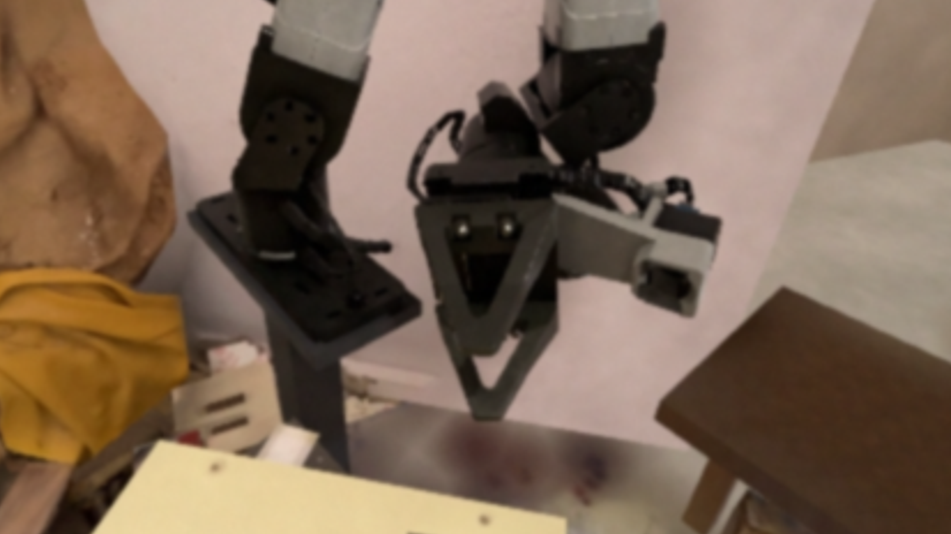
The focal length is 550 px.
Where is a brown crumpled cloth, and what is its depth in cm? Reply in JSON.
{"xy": [65, 180], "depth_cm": 68.6}
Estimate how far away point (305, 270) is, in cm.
37.2
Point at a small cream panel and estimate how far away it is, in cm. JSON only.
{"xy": [265, 394], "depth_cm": 86.3}
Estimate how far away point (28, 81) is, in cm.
66.0
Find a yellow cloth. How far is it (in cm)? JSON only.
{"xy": [63, 355], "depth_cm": 61.4}
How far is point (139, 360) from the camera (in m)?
0.673
